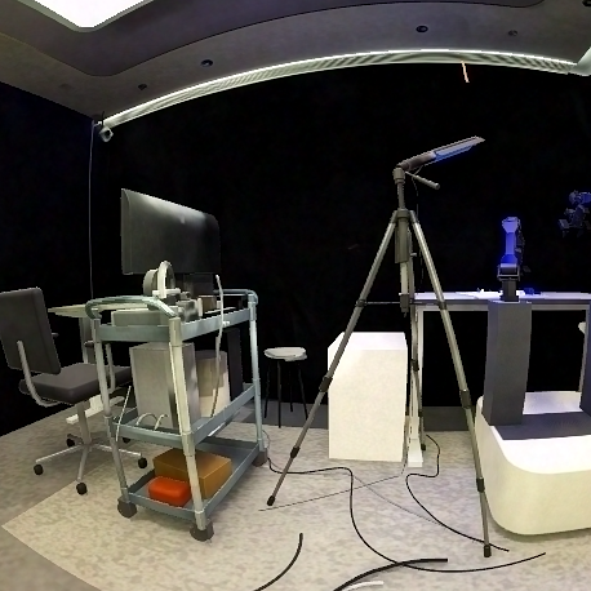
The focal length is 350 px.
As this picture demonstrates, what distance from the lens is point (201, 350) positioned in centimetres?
142.1

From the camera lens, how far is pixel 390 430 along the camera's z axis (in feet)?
4.997

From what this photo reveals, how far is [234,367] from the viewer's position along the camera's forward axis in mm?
1439

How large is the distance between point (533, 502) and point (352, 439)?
0.913 m

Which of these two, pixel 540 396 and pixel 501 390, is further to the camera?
pixel 540 396

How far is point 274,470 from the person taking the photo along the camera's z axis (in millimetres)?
1485

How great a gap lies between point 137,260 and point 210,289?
527 millimetres

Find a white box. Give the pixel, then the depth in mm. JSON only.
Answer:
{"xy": [373, 421], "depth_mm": 1543}

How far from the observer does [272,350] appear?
2.144 m

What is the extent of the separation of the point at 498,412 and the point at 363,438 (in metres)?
0.657

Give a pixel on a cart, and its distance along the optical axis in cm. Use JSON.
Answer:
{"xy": [150, 329], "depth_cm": 97.5}

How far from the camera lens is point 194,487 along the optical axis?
0.948 m

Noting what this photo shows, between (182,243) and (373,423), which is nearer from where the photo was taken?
(182,243)

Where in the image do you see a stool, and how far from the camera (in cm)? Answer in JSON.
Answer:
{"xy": [297, 354], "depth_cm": 202.2}

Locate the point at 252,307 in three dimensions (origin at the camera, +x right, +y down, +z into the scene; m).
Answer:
(-0.184, 0.052, 1.499)

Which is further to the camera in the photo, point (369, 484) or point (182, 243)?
point (369, 484)

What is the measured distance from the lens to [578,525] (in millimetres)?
733

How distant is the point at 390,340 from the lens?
1.717m

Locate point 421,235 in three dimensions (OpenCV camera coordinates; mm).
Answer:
(435, -211, 1168)

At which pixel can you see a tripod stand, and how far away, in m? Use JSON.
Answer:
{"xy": [443, 152], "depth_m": 1.261}

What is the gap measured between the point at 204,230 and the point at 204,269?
0.160m
